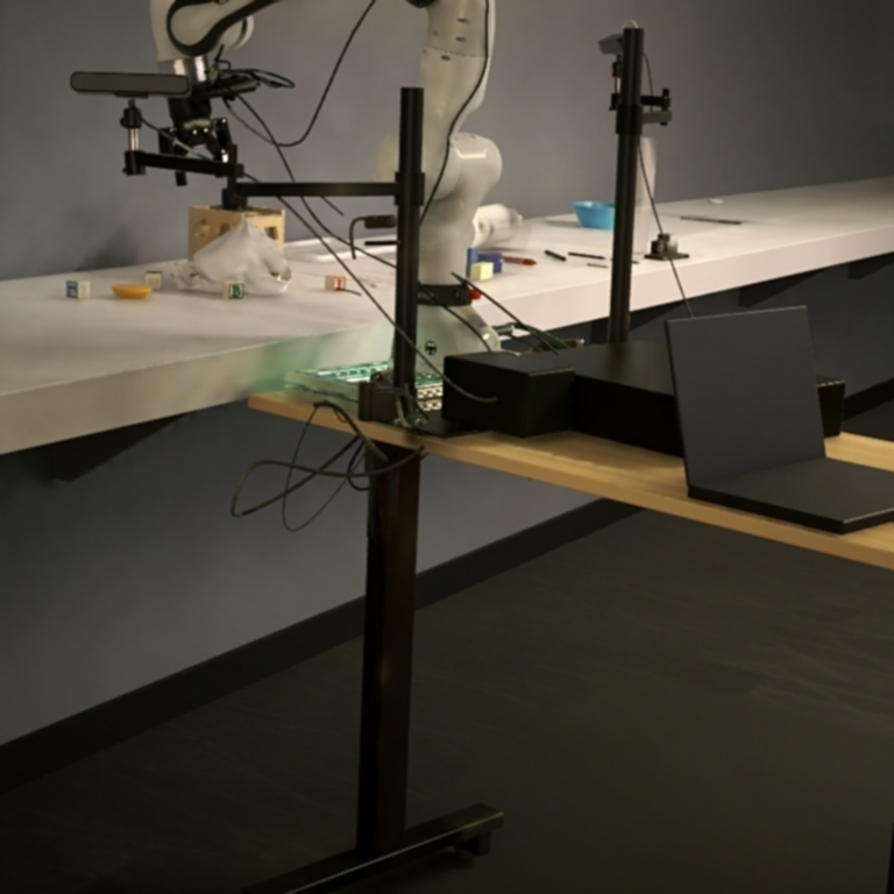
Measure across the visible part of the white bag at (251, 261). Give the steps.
Real size ≈ 18.4 cm
Endpoints: (200, 290), (280, 246)
Size in the image = √((280 − 200)² + (290 − 246)²) = 91 px
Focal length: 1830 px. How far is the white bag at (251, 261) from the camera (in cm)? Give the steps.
Depth = focal length × real size / size in the image = 1830 × 18.4 / 91 = 370.0 cm
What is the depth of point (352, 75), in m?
4.449
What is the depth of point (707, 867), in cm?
361.0
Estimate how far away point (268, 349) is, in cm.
304.1
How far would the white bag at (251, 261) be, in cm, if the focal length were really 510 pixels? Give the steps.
Depth = focal length × real size / size in the image = 510 × 18.4 / 91 = 103.1 cm
